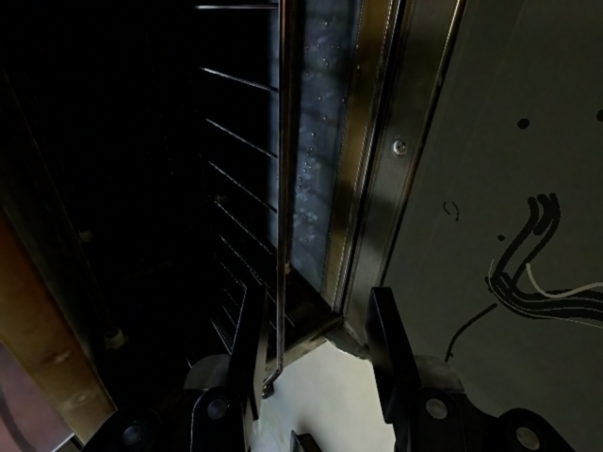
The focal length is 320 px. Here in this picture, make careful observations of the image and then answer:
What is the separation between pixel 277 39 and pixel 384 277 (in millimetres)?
188

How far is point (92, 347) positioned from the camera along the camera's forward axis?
23.6cm

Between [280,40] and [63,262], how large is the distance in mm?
241

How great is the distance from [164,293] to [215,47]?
24.3 cm

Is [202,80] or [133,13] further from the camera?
[202,80]

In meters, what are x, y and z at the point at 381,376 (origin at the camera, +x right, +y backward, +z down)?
(0.025, -0.100, 0.047)

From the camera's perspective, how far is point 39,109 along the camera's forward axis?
0.260 m

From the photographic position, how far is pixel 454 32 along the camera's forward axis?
0.137m

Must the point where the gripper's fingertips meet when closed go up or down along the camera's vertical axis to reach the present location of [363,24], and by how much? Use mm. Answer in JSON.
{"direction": "up", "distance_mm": 136}

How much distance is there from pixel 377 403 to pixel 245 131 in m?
0.364

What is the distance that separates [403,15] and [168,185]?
1.157 feet

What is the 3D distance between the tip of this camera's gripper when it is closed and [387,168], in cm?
10.0

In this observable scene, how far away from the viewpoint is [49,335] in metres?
0.122

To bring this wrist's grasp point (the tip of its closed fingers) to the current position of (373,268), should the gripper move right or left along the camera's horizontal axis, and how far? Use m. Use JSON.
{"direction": "right", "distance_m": 0.044}

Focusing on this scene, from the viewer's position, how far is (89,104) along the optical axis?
327 millimetres

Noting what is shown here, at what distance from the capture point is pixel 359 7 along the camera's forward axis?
16.7 centimetres

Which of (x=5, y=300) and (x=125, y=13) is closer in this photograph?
(x=5, y=300)

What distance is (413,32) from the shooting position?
5.88 inches

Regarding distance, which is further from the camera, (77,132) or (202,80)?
(202,80)

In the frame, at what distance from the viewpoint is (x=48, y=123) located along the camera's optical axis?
1.033 ft

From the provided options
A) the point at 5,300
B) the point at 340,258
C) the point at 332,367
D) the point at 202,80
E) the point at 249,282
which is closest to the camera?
the point at 5,300

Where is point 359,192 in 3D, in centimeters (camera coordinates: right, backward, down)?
(3.8, -20.8, -2.2)

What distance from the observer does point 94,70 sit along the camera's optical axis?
315 mm

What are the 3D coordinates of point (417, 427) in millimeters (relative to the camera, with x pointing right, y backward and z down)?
(27, -73, 46)

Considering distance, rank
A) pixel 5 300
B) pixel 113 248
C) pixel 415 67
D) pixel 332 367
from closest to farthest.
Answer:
pixel 5 300 < pixel 415 67 < pixel 113 248 < pixel 332 367

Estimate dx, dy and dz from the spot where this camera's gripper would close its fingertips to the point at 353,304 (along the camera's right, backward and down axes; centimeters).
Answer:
(3.6, -13.1, 3.2)
